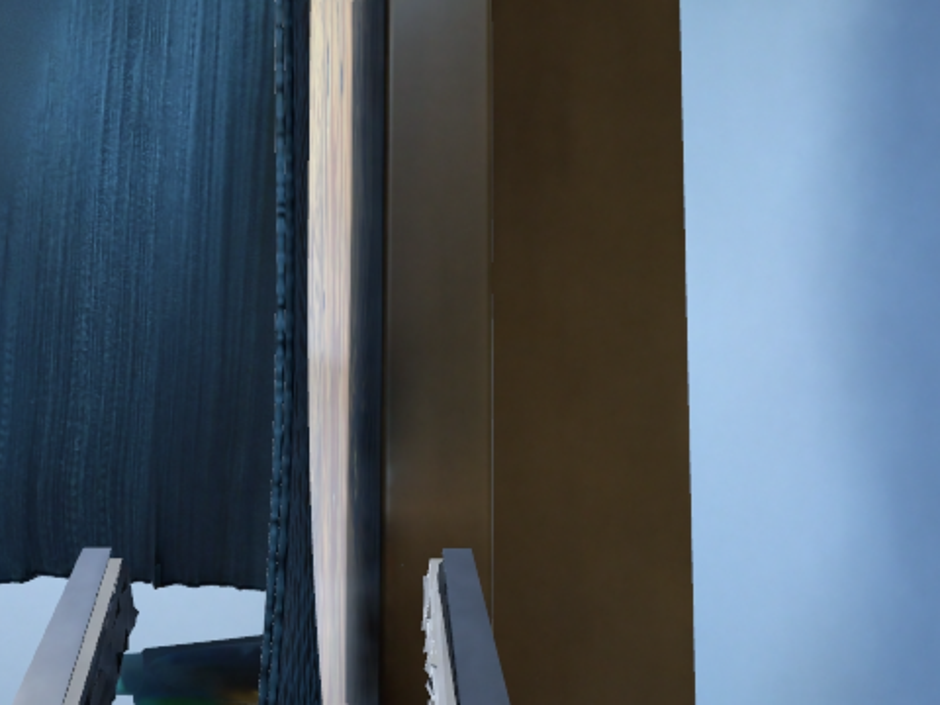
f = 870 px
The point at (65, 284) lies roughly 0.384 meters from the fingertips.
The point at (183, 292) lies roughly 0.370 meters from the fingertips.
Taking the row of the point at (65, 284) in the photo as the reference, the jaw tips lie below it.
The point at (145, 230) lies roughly 0.386 meters from the fingertips.
